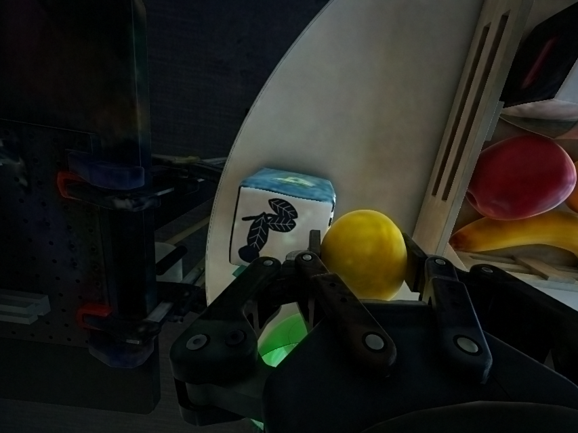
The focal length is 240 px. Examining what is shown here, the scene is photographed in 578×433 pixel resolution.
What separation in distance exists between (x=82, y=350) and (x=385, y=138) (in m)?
0.528

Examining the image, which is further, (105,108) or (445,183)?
(105,108)

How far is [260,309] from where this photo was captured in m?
0.116

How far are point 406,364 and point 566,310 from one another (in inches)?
2.63

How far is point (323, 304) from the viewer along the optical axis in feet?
0.269

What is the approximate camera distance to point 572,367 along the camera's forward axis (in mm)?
61

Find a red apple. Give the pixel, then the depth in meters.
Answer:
(528, 166), 0.175 meters

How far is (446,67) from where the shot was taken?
0.716ft

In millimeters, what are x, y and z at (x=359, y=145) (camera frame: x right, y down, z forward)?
(78, -76, 249)

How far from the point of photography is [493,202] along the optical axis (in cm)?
19.4

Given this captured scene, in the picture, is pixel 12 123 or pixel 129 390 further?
pixel 129 390

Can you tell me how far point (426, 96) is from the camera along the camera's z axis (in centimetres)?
22.8

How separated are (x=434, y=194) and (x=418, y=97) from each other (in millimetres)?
102

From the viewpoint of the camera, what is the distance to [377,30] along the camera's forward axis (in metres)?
0.216

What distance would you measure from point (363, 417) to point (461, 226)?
28.1cm

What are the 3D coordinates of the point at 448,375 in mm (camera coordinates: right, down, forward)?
(43, 42, 60)

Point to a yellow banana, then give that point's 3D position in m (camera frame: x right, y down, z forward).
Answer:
(465,239), at (0.188, 0.024, 0.233)

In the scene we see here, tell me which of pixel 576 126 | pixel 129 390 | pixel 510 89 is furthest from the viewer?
pixel 129 390

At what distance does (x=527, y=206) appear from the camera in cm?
18.2
